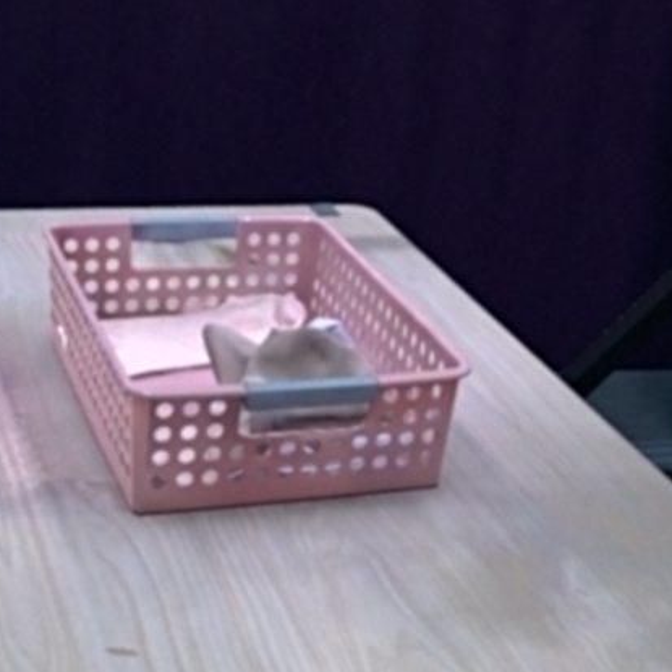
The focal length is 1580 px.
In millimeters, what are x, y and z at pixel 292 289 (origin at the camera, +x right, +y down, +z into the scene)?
(-33, -35, 1188)

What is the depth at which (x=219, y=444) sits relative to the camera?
2.967ft

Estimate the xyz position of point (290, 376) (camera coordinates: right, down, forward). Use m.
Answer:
(-0.028, 0.025, 0.984)

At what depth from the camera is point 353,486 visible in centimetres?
95.0

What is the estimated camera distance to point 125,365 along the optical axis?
3.554ft

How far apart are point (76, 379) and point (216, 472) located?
0.469 ft

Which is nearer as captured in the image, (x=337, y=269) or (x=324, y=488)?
(x=324, y=488)

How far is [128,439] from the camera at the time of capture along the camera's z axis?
900 millimetres

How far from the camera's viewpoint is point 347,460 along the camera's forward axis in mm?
940

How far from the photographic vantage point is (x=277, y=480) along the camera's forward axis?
929mm

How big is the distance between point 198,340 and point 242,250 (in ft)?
0.260

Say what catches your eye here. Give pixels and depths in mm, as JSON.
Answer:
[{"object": "pink basket", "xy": [107, 408], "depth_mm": 952}]

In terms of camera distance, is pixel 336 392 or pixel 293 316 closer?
pixel 336 392

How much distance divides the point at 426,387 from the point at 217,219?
0.940ft

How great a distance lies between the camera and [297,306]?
1.158 metres

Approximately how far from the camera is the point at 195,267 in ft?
3.797

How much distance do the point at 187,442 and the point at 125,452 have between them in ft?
0.131
